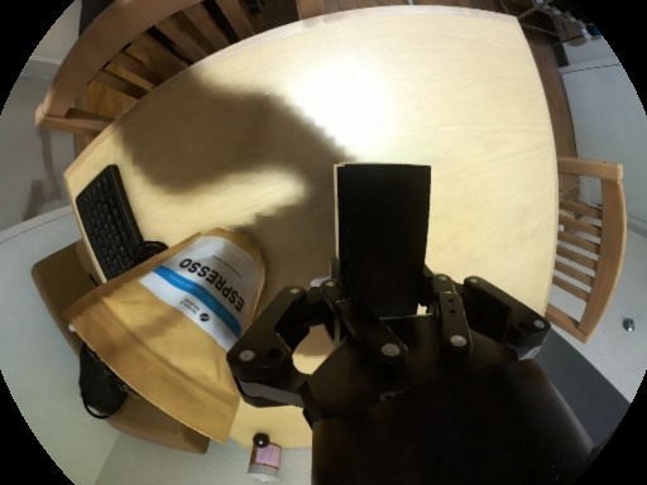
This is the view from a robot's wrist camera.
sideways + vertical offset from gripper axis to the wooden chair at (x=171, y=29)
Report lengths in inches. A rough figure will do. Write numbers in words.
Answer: ten inches to the left, eleven inches up
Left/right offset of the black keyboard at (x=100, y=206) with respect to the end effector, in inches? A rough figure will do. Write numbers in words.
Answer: sixteen inches to the left
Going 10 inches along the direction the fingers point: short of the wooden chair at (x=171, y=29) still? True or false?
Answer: false
